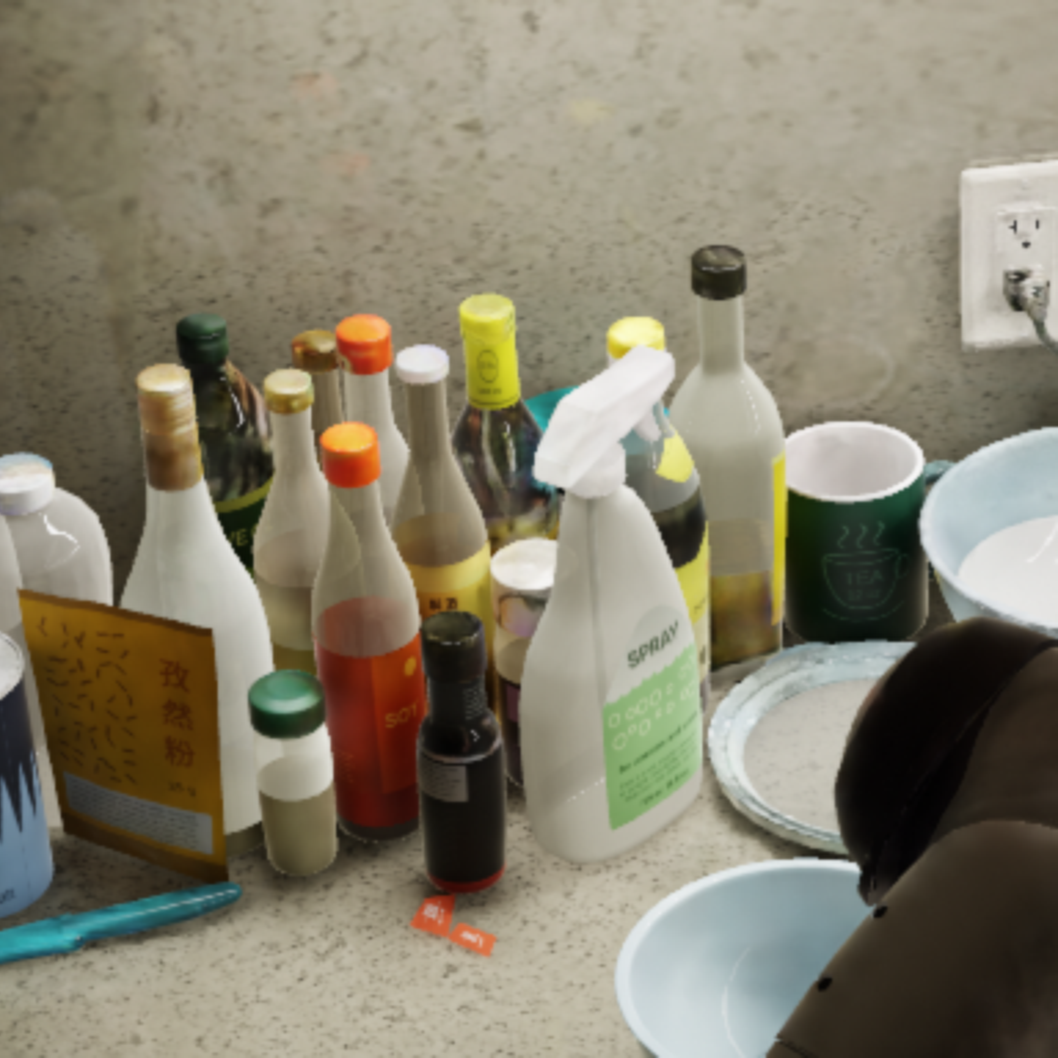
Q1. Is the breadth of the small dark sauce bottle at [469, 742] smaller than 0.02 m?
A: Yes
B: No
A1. B

